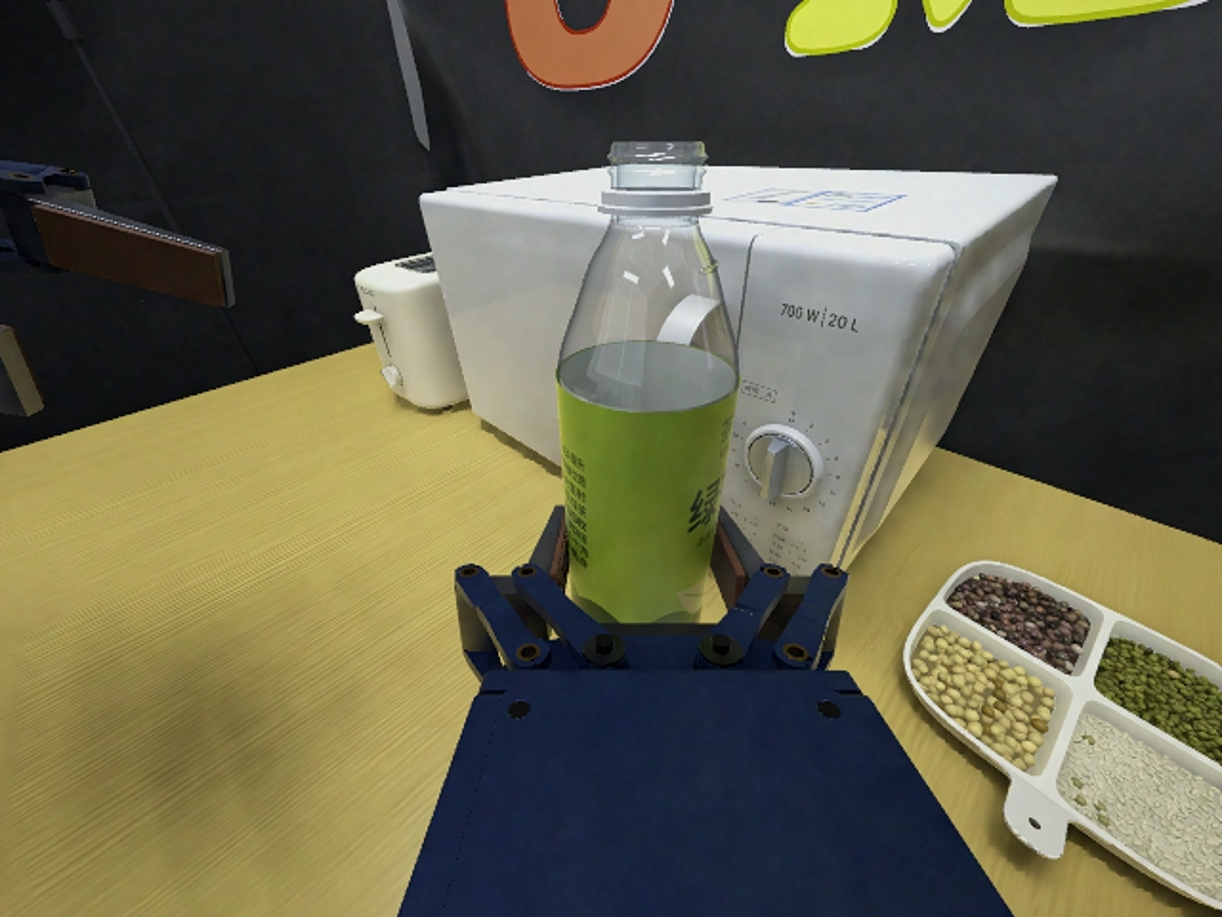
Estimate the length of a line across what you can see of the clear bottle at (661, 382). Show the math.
True size ≈ 5.8 cm
Edge pixels: (556, 382), (740, 382)
Size in the image = 740 - 556 = 184 px
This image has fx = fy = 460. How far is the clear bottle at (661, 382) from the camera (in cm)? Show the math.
Depth = focal length × true size / size in the image = 460 × 5.8 / 184 = 14.5 cm
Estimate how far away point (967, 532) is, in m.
0.398
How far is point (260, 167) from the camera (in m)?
0.854
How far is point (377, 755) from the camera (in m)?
0.270
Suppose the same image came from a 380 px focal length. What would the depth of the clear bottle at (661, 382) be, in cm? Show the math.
Depth = focal length × true size / size in the image = 380 × 5.8 / 184 = 12.0 cm
